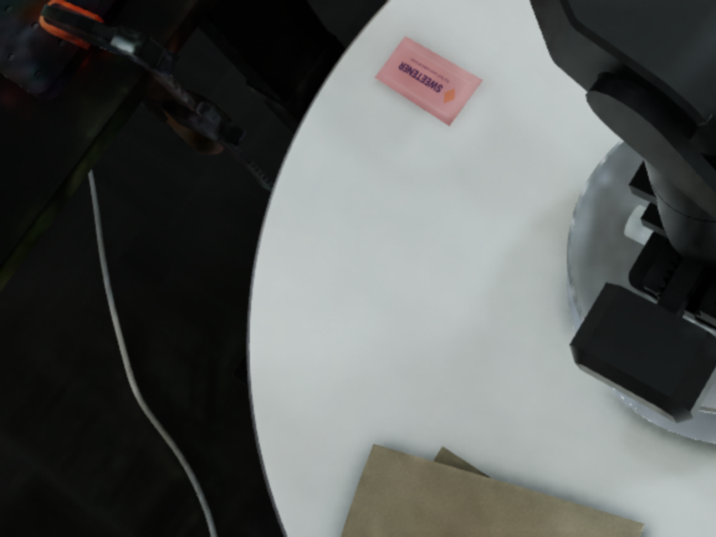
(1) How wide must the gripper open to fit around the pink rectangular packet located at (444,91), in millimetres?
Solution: 36
